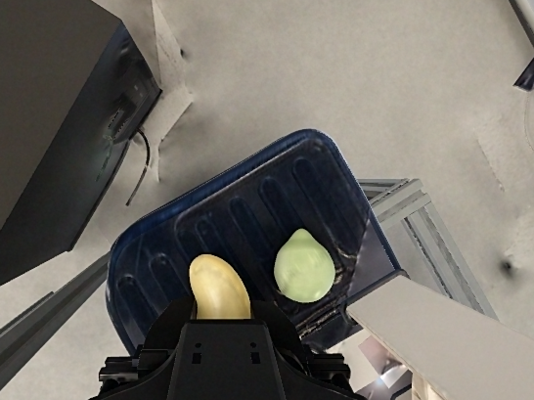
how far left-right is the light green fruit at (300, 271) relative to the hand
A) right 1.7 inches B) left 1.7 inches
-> A
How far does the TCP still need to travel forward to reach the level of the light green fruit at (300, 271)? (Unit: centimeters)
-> 0.8 centimeters.
